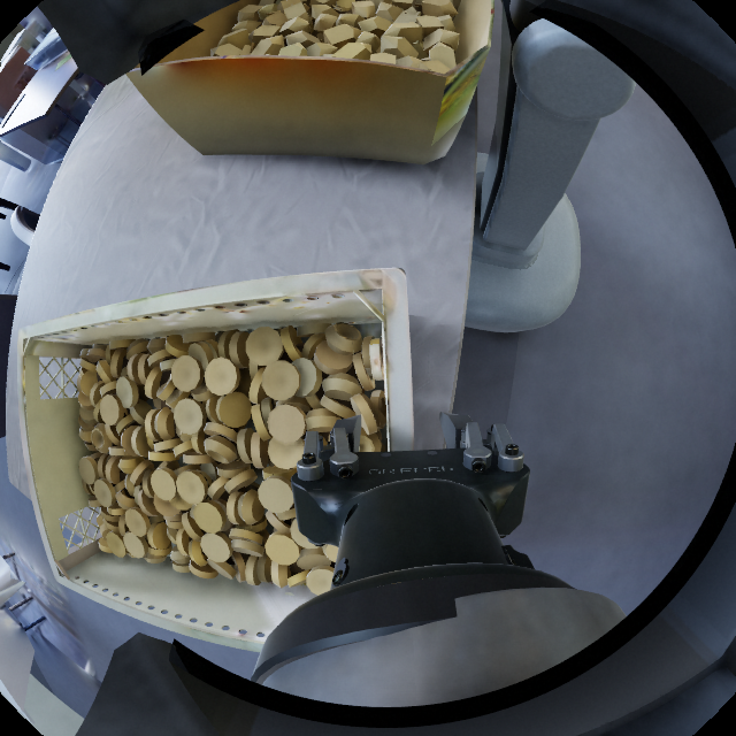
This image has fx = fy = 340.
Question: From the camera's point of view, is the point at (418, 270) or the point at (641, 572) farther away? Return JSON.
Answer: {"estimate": "point at (641, 572)"}

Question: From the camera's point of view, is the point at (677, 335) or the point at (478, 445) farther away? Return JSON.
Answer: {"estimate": "point at (677, 335)"}

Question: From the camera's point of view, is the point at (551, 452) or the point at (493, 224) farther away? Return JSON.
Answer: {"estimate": "point at (551, 452)"}

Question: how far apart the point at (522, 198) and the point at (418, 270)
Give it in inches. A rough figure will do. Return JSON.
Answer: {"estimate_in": 14}

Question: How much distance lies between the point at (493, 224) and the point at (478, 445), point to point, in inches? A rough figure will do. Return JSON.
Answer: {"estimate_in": 27}

